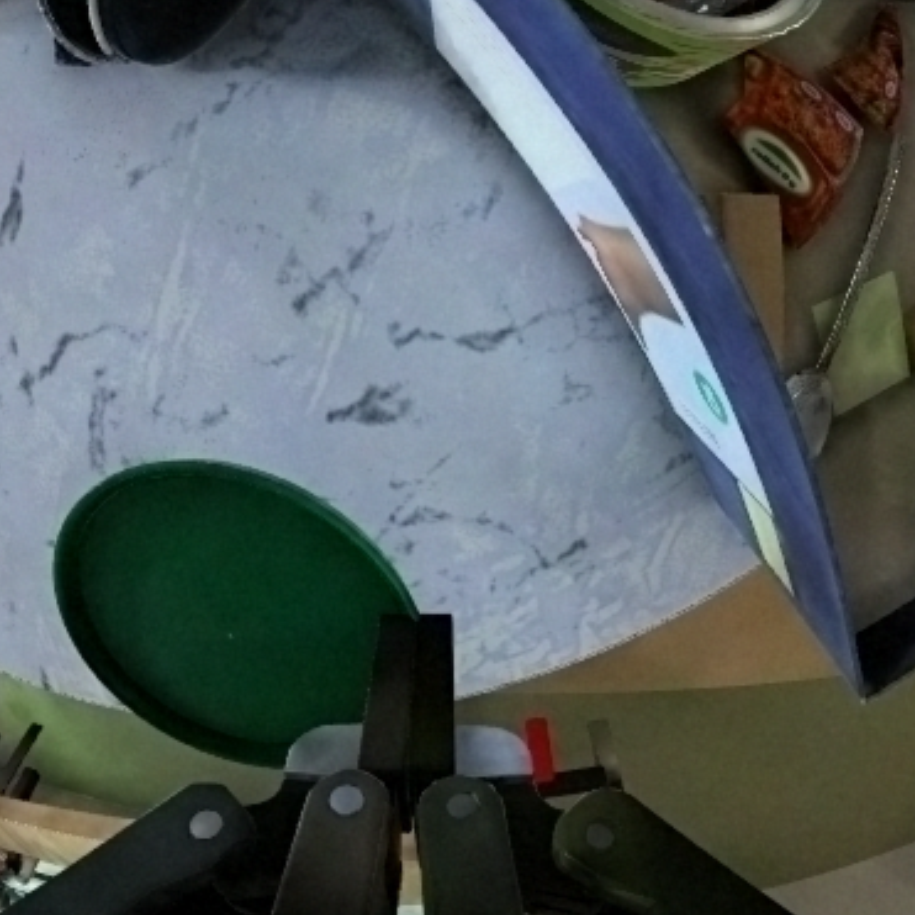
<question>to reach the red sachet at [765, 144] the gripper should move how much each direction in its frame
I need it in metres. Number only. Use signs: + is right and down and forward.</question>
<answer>+0.117, -0.122, +0.105</answer>
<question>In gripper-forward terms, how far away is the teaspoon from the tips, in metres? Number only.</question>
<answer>0.110</answer>
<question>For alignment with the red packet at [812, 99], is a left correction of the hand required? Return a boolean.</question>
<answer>false</answer>
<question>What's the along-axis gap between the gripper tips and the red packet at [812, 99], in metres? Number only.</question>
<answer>0.105</answer>
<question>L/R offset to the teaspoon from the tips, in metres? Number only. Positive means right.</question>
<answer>+0.154</answer>
